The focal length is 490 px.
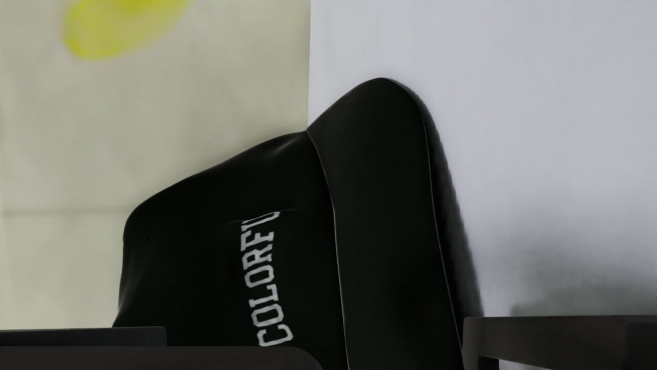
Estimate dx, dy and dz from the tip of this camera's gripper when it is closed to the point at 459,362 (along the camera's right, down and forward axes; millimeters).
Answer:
(47, 10, 12)

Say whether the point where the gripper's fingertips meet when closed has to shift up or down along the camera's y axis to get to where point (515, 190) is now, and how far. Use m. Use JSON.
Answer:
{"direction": "up", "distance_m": 0.046}

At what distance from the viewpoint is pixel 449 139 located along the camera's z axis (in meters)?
0.18

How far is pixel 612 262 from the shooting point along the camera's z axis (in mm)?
121

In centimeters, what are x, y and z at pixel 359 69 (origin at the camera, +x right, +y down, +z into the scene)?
(1.6, -5.9, 25.4)

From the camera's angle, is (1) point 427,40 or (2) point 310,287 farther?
(2) point 310,287

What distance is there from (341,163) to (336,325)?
7.8cm

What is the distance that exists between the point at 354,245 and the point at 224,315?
0.08 meters

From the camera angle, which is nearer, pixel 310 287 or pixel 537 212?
pixel 537 212

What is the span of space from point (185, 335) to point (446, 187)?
146 millimetres

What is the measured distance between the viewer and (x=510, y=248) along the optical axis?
0.15 meters

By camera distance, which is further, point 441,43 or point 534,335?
point 441,43

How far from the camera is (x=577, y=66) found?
0.13m

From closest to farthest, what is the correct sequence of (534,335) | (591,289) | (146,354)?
(146,354) < (534,335) < (591,289)

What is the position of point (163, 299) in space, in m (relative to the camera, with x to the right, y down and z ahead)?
(-0.081, 0.056, 0.243)

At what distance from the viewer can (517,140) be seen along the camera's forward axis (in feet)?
0.49

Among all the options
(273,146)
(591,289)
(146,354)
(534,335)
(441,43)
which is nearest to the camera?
(146,354)

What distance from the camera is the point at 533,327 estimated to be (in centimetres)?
10.1

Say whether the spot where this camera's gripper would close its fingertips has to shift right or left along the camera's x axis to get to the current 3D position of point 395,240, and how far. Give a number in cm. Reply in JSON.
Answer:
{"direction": "right", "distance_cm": 3.0}

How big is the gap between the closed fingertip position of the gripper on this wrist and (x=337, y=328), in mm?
90

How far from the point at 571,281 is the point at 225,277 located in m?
0.17

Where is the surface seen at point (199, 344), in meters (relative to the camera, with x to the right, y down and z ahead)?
(-0.063, 0.078, 0.241)

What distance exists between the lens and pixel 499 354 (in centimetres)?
11.9

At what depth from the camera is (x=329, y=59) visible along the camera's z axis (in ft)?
0.96

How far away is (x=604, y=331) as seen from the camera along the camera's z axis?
7.8 centimetres

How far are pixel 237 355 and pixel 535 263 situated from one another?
4.13 inches

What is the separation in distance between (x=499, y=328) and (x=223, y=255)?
16.2 cm
